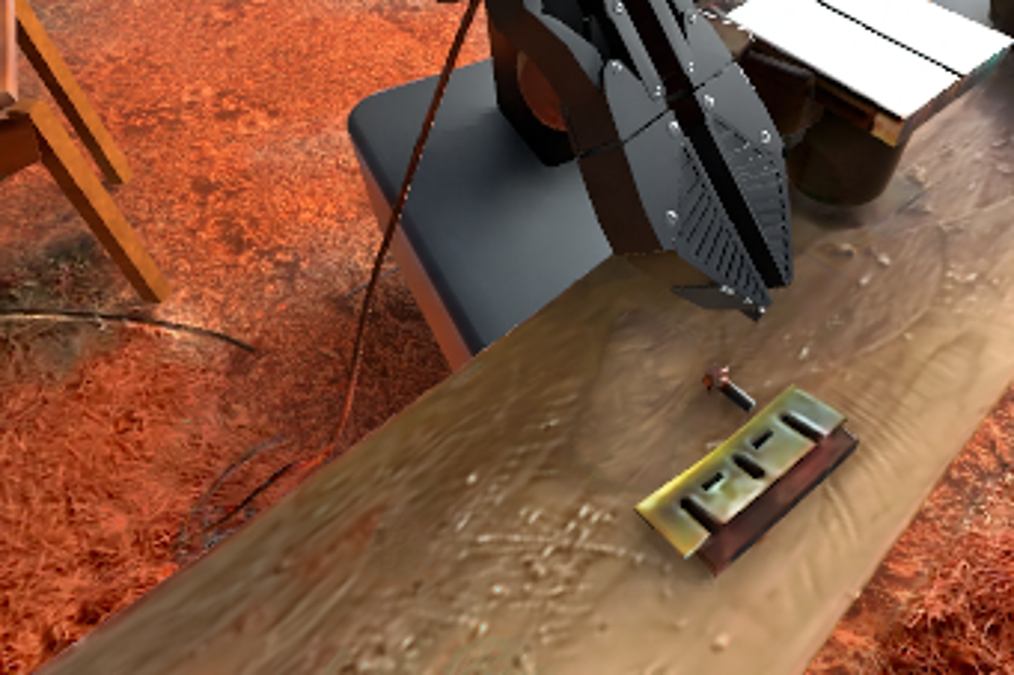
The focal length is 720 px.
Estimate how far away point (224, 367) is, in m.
1.193
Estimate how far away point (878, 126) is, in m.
0.279
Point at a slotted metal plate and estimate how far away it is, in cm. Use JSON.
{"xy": [759, 489], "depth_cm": 24.8}
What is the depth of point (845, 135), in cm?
31.0
